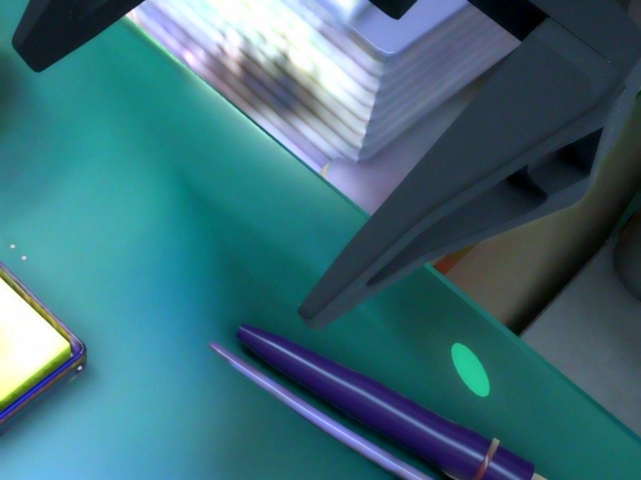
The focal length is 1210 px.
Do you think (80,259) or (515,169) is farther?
(80,259)

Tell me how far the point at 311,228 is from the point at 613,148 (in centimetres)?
47.9

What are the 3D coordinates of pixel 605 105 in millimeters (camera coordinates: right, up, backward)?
(55, 26, -235)

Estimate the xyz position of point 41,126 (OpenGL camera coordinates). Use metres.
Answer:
(-0.104, 0.042, -0.451)

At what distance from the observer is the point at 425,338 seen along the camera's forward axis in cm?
42.5

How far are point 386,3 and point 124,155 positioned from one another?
0.561 ft

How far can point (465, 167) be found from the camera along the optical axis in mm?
241

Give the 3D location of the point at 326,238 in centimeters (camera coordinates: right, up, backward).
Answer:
(0.2, 0.1, -44.2)

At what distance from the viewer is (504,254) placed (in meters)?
0.816

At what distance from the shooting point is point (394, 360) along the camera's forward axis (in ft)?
1.373

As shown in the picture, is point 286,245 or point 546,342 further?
point 546,342

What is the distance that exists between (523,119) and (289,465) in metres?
0.189

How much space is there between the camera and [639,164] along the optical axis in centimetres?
102.4

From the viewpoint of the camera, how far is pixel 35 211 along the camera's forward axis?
43.1 centimetres

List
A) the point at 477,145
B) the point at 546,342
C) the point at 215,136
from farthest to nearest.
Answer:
the point at 546,342 > the point at 215,136 > the point at 477,145

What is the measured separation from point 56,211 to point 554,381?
186 mm

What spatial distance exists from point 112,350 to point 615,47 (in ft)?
0.739

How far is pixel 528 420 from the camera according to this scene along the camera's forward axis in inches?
16.27

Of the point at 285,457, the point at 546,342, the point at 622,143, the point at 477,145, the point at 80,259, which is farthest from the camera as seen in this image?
the point at 546,342

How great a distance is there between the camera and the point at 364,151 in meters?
0.676

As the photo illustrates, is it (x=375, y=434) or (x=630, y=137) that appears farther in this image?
(x=630, y=137)

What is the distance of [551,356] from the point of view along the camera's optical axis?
1.001 metres

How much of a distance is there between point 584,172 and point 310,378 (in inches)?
5.90
